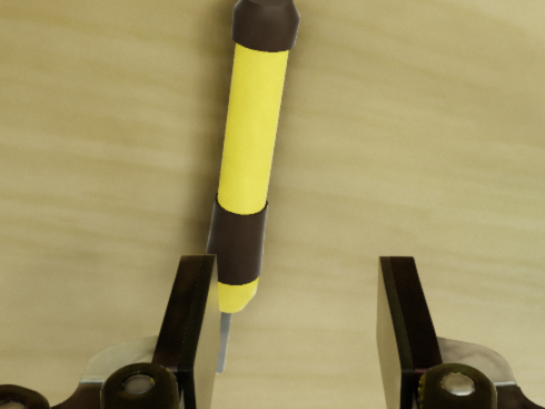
vertical offset, wrist-cam image, gripper line to pixel <202, 18>
(in millimetres)
up: 54 millimetres

fingers -> pixel <67, 168>: lateral, vertical, depth, in millimetres?
left: 50 millimetres, up: 23 millimetres, forward: 14 millimetres

Which way is pixel <202, 18>, left or right of the gripper jaws?
left

